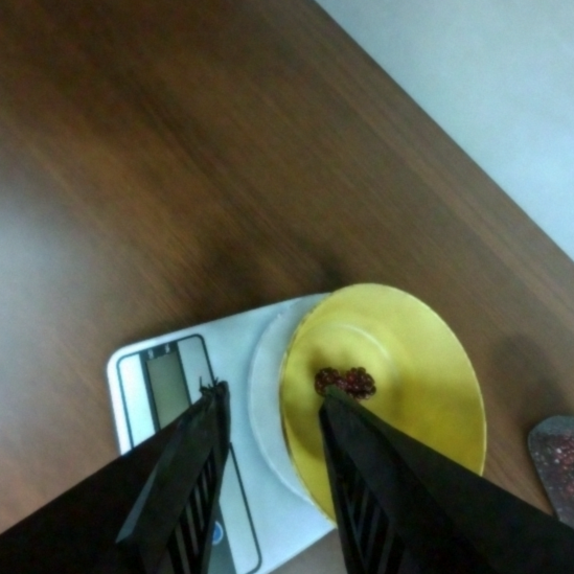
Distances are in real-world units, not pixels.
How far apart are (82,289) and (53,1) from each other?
328 millimetres

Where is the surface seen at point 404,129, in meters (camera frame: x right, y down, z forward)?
(0.180, -0.244, 0.370)

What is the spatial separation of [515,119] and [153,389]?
1.856 feet

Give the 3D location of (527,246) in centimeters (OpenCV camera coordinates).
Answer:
(37.3, -5.9, 36.9)

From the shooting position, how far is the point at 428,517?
0.031m

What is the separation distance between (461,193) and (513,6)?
20.8 centimetres

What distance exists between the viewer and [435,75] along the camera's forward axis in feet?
1.250

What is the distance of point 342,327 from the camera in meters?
0.163

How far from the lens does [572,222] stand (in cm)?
37.7

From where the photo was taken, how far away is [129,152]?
0.201m

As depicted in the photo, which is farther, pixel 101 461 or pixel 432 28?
pixel 432 28

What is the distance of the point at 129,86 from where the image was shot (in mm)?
227

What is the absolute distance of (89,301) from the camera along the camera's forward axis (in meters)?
0.149

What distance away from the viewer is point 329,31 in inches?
15.72

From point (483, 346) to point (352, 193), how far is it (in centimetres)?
23.7

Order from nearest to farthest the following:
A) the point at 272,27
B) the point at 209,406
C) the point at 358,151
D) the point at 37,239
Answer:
the point at 209,406, the point at 37,239, the point at 358,151, the point at 272,27

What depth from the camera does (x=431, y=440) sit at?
0.428 feet

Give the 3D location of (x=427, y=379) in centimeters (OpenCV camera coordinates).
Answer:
(9.2, 6.3, 14.7)

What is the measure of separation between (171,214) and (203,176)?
56mm

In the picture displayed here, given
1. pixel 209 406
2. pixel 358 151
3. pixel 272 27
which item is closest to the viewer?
pixel 209 406

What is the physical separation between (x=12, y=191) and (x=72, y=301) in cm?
10.2

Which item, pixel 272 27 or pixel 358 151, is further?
pixel 272 27
